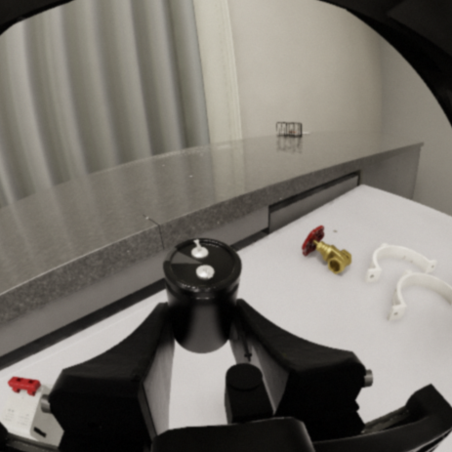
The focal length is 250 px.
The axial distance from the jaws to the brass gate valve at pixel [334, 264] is 0.186 m.
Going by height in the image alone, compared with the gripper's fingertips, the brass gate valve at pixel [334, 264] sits higher.
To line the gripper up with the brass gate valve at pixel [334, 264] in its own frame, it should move 0.198 m to the right and 0.047 m down.
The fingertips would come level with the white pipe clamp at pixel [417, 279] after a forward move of 0.115 m.
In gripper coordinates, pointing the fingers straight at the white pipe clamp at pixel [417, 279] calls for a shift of 0.310 m to the right and 0.047 m down.
